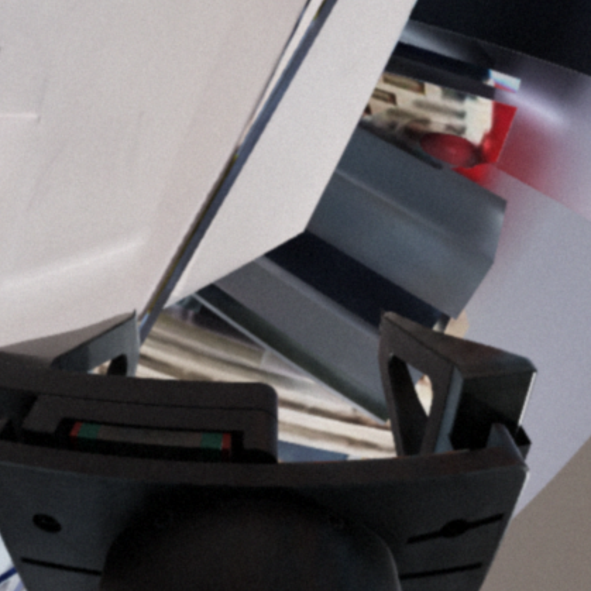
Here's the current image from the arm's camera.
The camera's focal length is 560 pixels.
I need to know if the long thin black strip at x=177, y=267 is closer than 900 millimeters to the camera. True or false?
true

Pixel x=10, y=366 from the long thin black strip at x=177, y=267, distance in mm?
592 millimeters

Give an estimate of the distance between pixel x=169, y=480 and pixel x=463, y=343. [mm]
83 millimeters

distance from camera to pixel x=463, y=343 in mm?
143 millimeters

